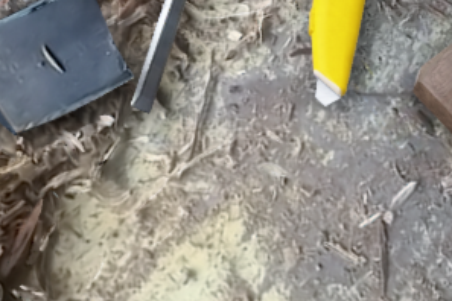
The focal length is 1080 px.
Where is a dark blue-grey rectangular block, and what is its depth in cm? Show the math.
Location: (23, 69)
Opposite edges: (20, 16), (68, 113)
Size in pixels = √((68 − 20)² + (113 − 16)²) = 108 px
Physical size ≈ 5.7 cm
Depth = focal length × physical size / size in pixels = 1080 × 5.7 / 108 = 57.0 cm
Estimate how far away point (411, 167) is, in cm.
60.0
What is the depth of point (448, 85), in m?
0.603
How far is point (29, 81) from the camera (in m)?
0.565
